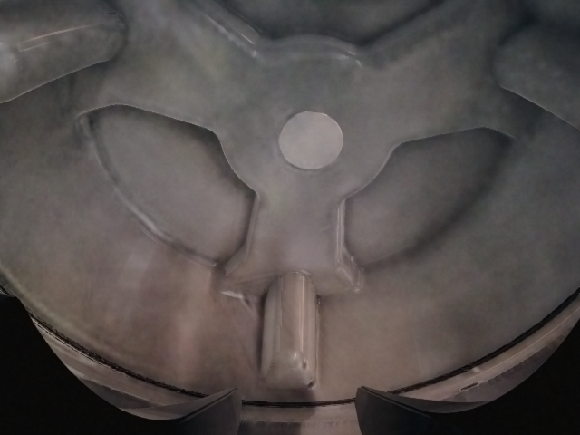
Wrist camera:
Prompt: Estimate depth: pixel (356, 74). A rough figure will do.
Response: 0.10 m

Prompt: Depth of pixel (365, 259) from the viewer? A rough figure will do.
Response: 0.19 m

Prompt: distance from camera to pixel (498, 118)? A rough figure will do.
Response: 0.10 m

